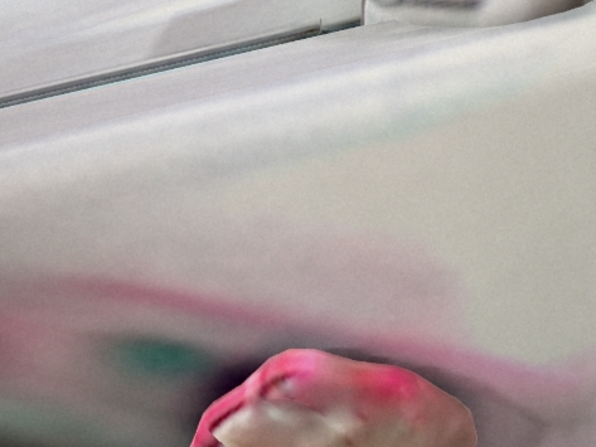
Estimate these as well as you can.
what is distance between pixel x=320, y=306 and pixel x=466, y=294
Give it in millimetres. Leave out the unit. 27
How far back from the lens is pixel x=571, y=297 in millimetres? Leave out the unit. 107
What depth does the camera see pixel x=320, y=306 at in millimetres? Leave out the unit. 107
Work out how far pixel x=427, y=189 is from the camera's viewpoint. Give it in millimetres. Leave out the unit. 93
